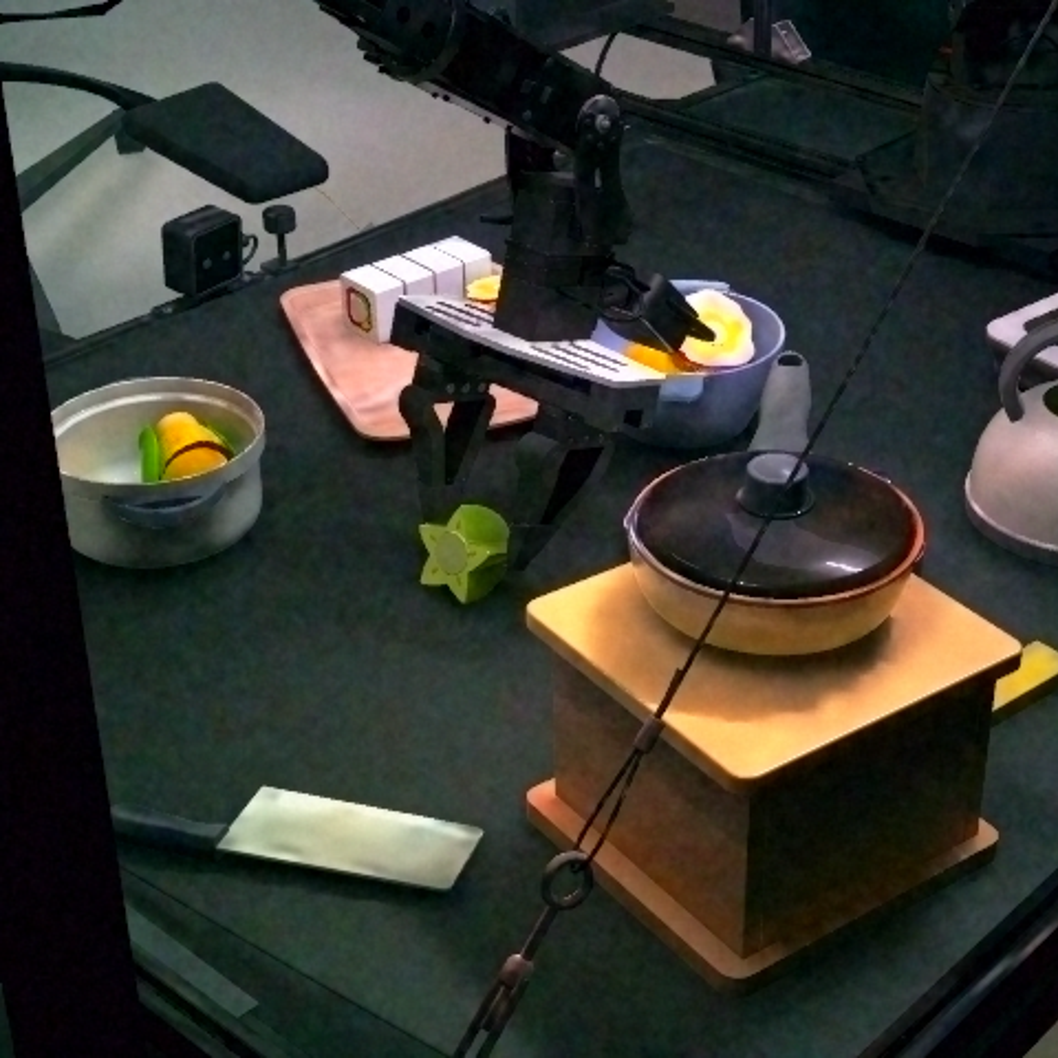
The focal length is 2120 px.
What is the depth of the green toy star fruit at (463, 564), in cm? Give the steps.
True size ≈ 5.0 cm
Opposite edges: (463, 505), (463, 603)
Size in pixels = 603 - 505 = 98 px
Distance from the camera = focal length * true size / size in pixels = 2120 * 5.0 / 98 = 108.2 cm
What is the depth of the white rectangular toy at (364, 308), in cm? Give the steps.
True size ≈ 4.3 cm
Opposite edges: (357, 335), (376, 269)
Size in pixels = sqrt((376 - 357)^2 + (335 - 269)^2) = 69 px
Distance from the camera = focal length * true size / size in pixels = 2120 * 4.3 / 69 = 132.1 cm
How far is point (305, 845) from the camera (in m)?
0.906
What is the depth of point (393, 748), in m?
0.978
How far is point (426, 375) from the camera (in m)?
1.077
